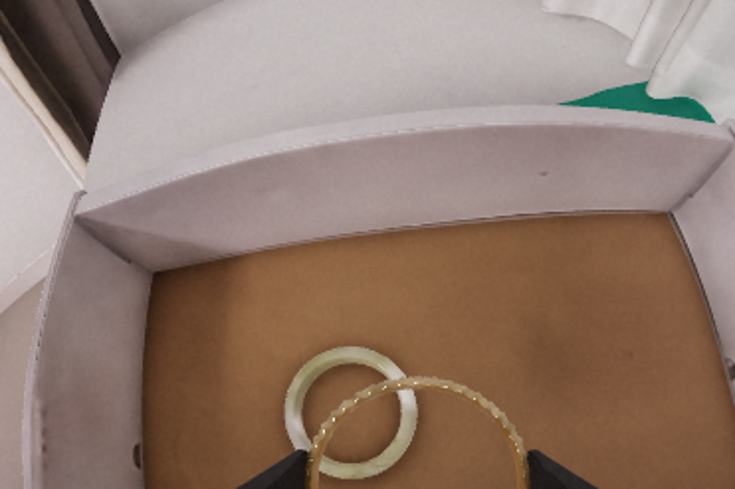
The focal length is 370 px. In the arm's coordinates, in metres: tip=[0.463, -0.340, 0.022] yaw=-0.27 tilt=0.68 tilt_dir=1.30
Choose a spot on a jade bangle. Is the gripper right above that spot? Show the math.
Jade bangle: pixel (391, 371)
Going straight down, the gripper lands at: (417, 454)
Gap right in the image ≈ -0.016 m
Gap up in the image ≈ 0.049 m
Image right, in the arm's axes = (cos(yaw), sin(yaw)) = (cos(-0.27), sin(-0.27)) = (0.964, -0.267)
Image up, in the arm's axes = (-sin(yaw), cos(yaw)) = (0.267, 0.964)
Move = gap right × image right + gap up × image up = -0.016 × (0.964, -0.267) + 0.049 × (0.267, 0.964) = (-0.002, 0.052) m
New position = tip + move = (0.463, -0.340) + (-0.002, 0.052) = (0.461, -0.288) m
Distance to move = √((-0.002)² + 0.052²) = 0.052 m
Lined up (within 0.02 m)? 0.052 ≥ 0.02, so no
